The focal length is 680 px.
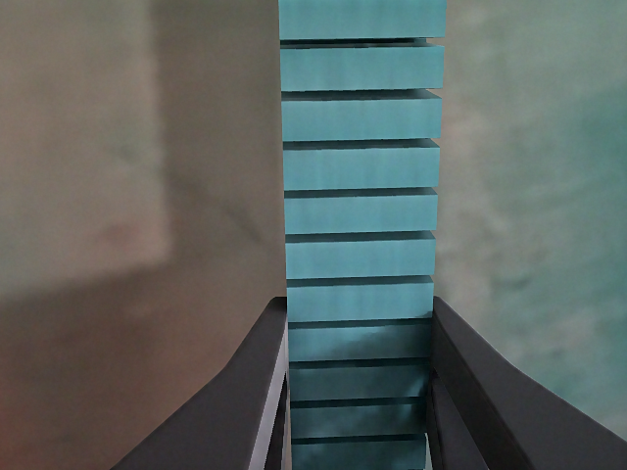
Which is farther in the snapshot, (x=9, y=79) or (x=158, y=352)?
(x=158, y=352)

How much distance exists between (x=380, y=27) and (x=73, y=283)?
0.443ft

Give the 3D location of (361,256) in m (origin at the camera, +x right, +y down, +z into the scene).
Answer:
(0.008, 0.004, 0.121)

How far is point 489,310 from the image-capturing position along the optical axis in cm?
21.3

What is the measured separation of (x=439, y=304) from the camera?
5.02 inches

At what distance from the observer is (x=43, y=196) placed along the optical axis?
195 mm

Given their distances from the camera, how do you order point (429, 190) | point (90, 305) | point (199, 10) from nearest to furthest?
point (429, 190), point (199, 10), point (90, 305)

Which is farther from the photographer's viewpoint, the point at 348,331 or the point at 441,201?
the point at 441,201

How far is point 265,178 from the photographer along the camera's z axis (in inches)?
7.74

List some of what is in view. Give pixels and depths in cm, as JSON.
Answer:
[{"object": "narrow teal grooved strip", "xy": [347, 389], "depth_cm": 12.9}]

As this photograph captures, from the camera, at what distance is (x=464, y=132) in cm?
19.5

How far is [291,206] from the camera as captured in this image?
117 mm

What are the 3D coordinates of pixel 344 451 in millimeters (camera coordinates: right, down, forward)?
(6, 43, 133)

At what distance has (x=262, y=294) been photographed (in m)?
0.208

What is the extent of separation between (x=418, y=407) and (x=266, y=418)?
1.85 inches

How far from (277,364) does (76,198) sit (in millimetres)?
114

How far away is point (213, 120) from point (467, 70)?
0.238 feet

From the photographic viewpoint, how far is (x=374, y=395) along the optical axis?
5.10 inches
